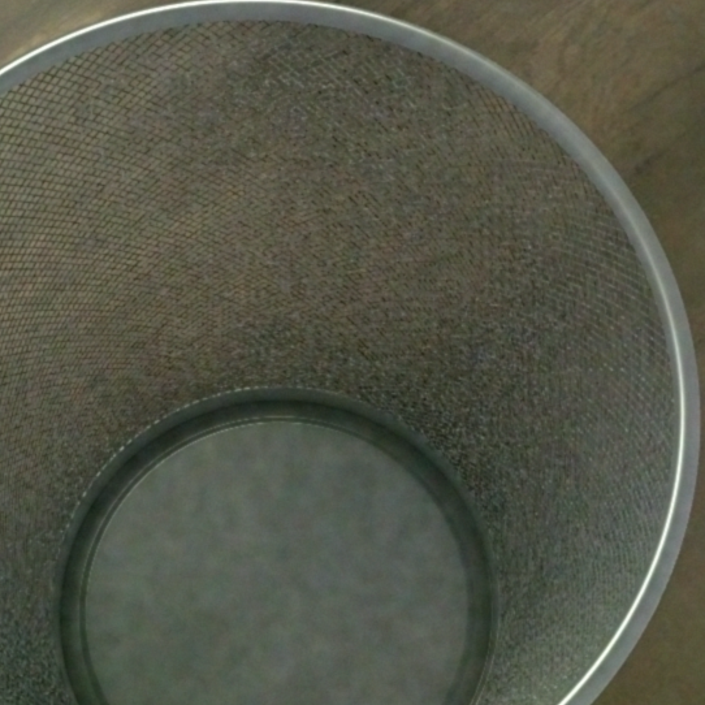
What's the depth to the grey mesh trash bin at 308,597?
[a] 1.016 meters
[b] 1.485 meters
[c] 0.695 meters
[c]
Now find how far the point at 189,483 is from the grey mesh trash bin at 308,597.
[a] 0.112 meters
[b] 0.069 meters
[b]
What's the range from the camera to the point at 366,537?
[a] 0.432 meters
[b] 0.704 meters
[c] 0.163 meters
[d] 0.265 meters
[b]
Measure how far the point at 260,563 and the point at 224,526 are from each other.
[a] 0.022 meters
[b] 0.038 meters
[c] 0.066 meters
[a]
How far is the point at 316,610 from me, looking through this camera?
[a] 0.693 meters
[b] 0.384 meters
[a]
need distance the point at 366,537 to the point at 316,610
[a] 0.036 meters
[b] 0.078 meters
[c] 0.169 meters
[a]
